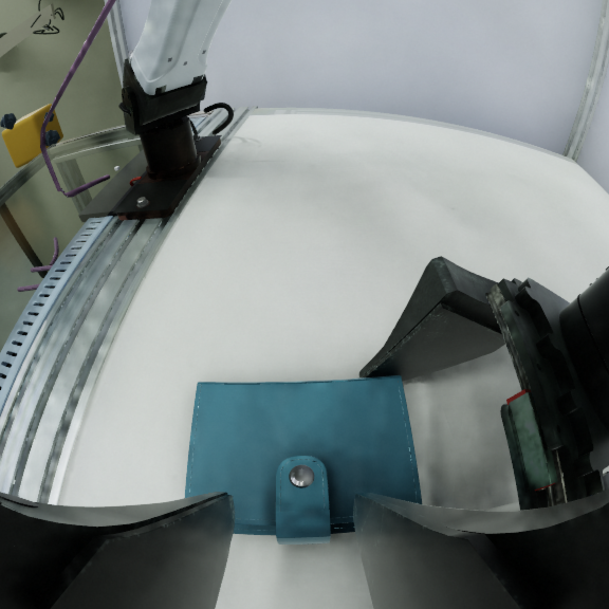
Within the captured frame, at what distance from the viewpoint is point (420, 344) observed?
13.7 cm

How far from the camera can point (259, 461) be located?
12.8cm

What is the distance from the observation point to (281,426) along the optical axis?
0.455 ft

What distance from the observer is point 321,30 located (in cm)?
41.3

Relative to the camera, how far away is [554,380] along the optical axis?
2.94 inches

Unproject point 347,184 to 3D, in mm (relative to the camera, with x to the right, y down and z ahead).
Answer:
(46, -127, 312)

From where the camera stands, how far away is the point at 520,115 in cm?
47.6

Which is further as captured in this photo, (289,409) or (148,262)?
(148,262)

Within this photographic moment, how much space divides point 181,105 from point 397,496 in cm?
36.4

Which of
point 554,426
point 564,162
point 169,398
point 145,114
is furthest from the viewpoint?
point 564,162

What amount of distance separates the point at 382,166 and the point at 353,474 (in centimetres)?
33.3

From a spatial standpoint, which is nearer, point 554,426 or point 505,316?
point 554,426

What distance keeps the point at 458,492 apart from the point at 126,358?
0.701 ft

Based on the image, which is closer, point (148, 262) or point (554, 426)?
point (554, 426)

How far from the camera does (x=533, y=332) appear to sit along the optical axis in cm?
8.5

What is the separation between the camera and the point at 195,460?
0.127 m

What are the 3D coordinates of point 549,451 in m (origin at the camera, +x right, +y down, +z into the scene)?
(0.070, 0.042, 0.063)

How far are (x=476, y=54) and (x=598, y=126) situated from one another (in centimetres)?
33.9

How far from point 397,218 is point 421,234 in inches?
1.13

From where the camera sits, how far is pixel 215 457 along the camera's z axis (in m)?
0.128

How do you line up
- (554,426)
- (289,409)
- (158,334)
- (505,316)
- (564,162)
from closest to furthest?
(554,426)
(505,316)
(289,409)
(158,334)
(564,162)

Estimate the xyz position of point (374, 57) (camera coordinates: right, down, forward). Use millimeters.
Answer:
(135, -461, 447)

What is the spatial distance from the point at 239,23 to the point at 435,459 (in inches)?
26.86
